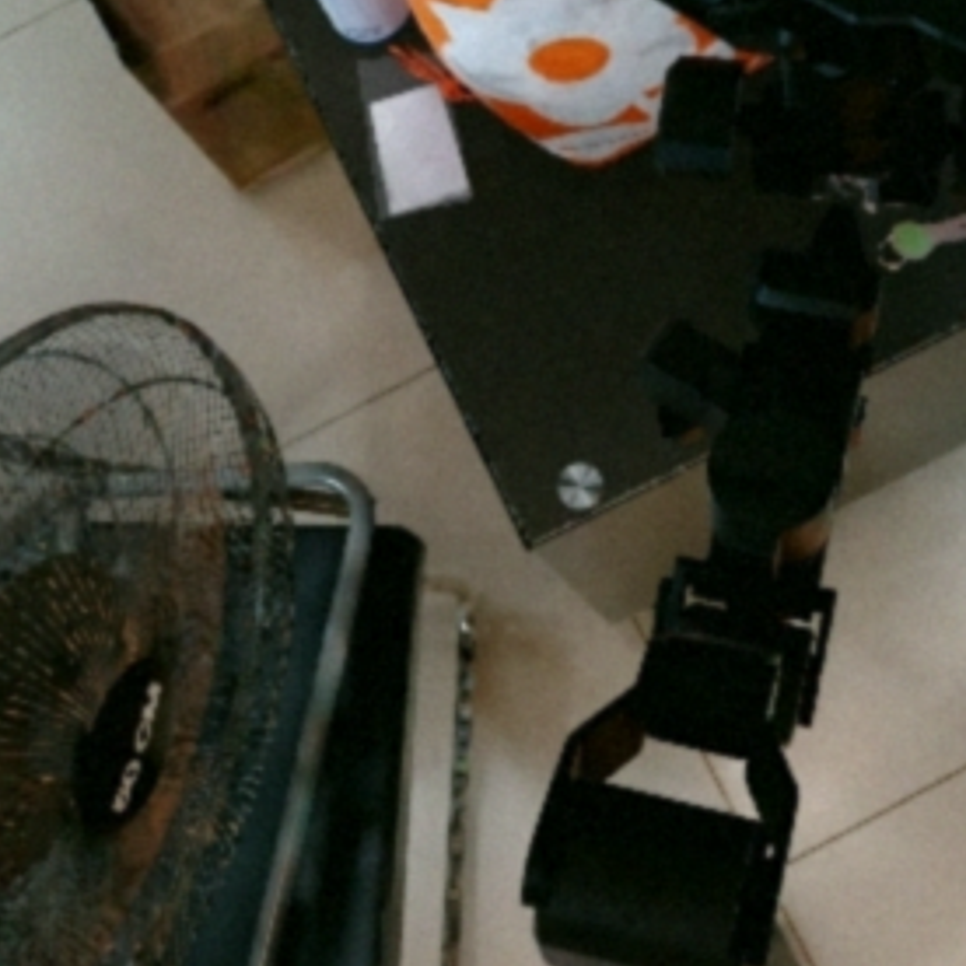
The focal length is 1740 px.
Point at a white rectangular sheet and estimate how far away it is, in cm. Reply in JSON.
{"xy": [428, 155], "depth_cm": 122.4}
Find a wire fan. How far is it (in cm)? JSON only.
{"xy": [50, 519], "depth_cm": 98.1}
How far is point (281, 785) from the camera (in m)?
1.274
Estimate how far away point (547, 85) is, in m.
1.092
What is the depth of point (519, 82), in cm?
109.1
